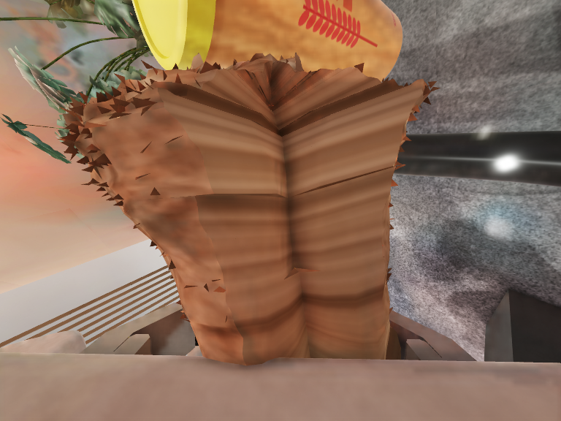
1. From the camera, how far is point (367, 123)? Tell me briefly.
3.4 centimeters or so.
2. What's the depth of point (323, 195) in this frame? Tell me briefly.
Approximately 3.9 centimeters.
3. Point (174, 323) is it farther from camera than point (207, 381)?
yes
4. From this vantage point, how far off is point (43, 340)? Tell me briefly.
That's 16.8 centimeters.
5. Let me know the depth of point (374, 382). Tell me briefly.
About 3.2 centimeters from the camera.
